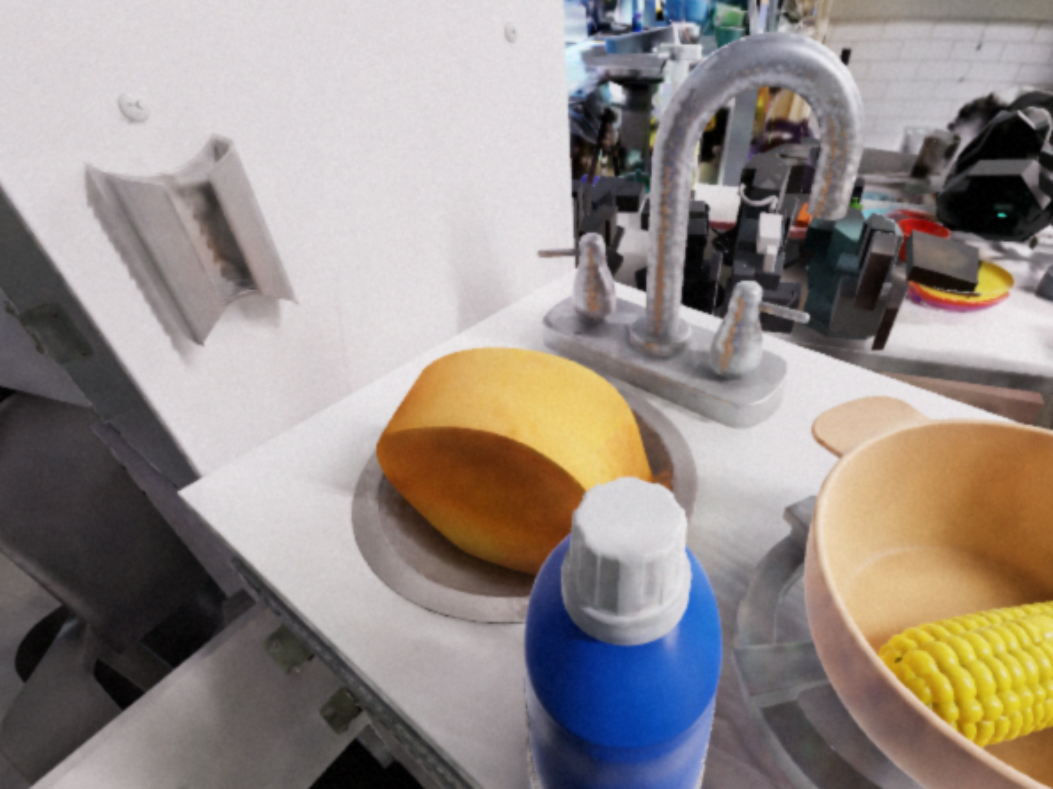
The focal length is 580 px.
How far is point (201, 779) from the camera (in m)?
0.34
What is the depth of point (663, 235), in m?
0.29
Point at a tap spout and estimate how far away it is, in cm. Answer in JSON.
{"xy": [723, 71], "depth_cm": 24.7}
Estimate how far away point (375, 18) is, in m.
0.26
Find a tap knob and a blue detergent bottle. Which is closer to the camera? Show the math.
Tap knob: at (744, 345), depth ≈ 30.0 cm
Blue detergent bottle: at (585, 740), depth ≈ 10.8 cm
Compare the depths: 10.8 < 30.0
Closer: blue detergent bottle
